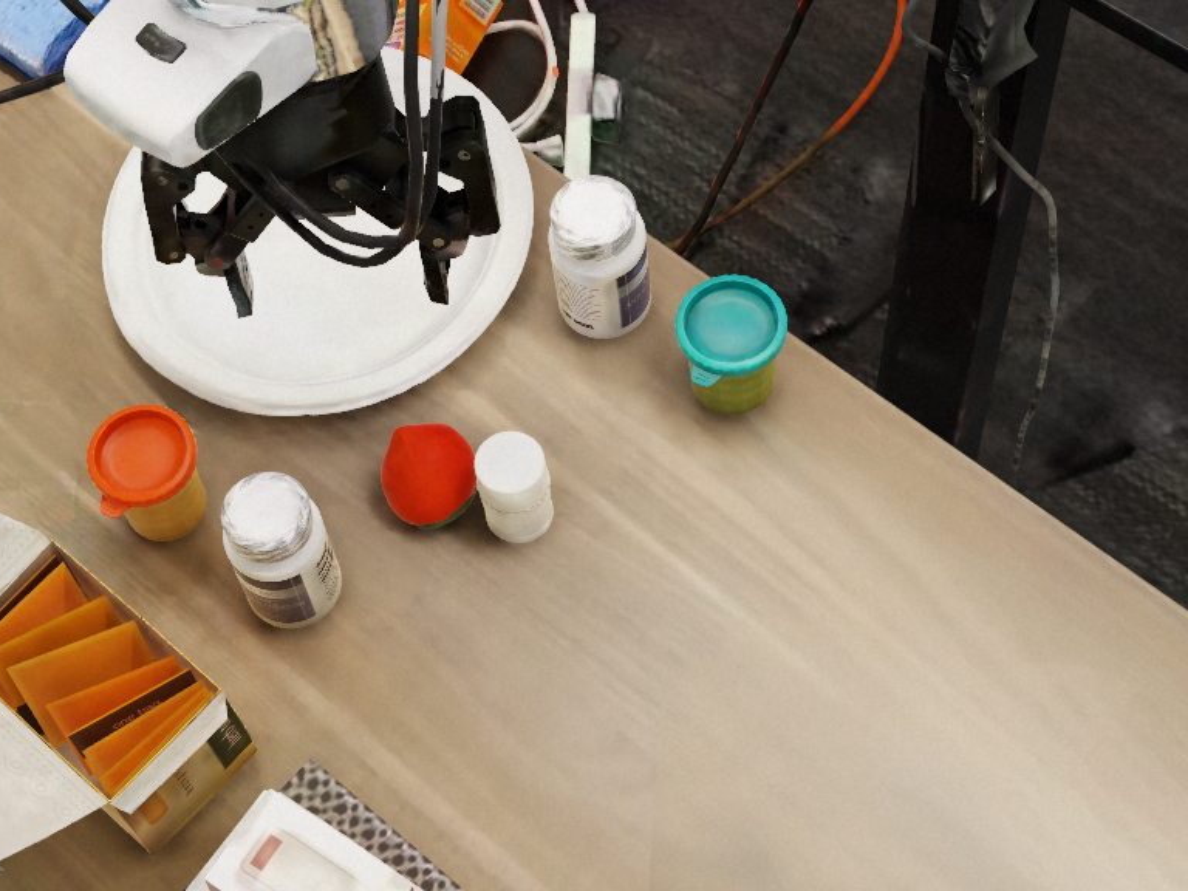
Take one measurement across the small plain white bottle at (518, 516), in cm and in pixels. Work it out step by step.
Actual size ~ 3.1 cm
Opposite edges: (487, 521), (553, 512)
Apparent size = sqrt((553 - 487)**2 + (521 - 512)**2) = 67 px
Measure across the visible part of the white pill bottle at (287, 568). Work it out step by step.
Actual size ~ 4.5 cm
Opposite edges: (241, 585), (333, 553)
Apparent size = sqrt((333 - 241)**2 + (585 - 553)**2) = 97 px
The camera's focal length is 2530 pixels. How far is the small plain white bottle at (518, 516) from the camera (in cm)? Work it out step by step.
Depth = focal length * actual size / apparent size = 2530 * 3.1 / 67 = 117.1 cm
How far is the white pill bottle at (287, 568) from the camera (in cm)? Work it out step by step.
Depth = focal length * actual size / apparent size = 2530 * 4.5 / 97 = 117.4 cm
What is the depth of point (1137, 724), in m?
1.108
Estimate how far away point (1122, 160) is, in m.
2.458
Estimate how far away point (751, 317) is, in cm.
117.1
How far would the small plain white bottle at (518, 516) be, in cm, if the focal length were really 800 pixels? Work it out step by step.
Depth = focal length * actual size / apparent size = 800 * 3.1 / 67 = 37.0 cm
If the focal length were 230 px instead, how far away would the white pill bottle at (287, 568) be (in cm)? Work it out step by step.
Depth = focal length * actual size / apparent size = 230 * 4.5 / 97 = 10.7 cm
